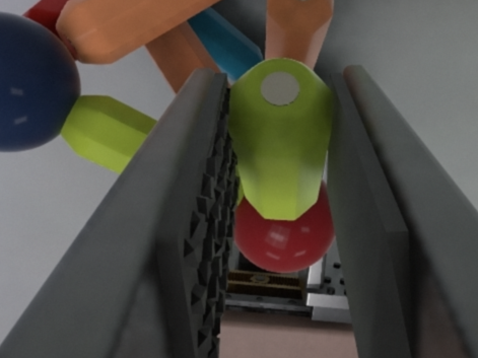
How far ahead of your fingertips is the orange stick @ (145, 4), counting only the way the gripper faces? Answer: ~0.050 m
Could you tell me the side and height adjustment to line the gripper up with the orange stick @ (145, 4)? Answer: 0.035 m to the left, 0.016 m up
